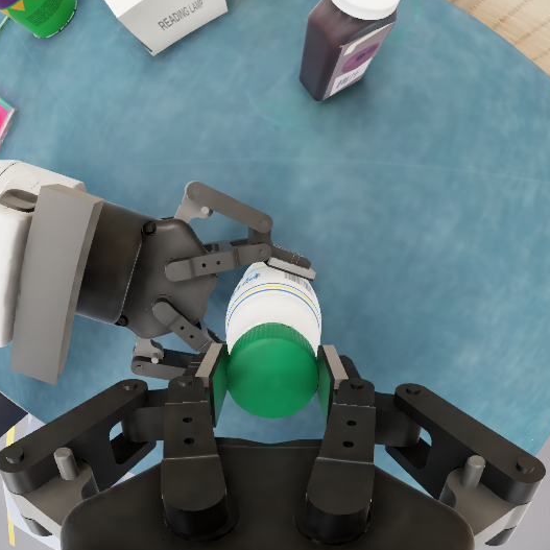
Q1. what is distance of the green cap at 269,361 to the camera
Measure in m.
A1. I'd estimate 0.140 m.

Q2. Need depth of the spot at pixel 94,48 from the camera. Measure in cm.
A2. 29.5 cm, roughly.

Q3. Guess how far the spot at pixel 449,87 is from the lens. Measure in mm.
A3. Around 300 mm.

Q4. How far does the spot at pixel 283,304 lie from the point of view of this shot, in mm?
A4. 180 mm, roughly.

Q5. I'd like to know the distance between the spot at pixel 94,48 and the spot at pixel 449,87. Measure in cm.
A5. That's roughly 40.6 cm.

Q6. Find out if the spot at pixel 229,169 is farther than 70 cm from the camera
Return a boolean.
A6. False

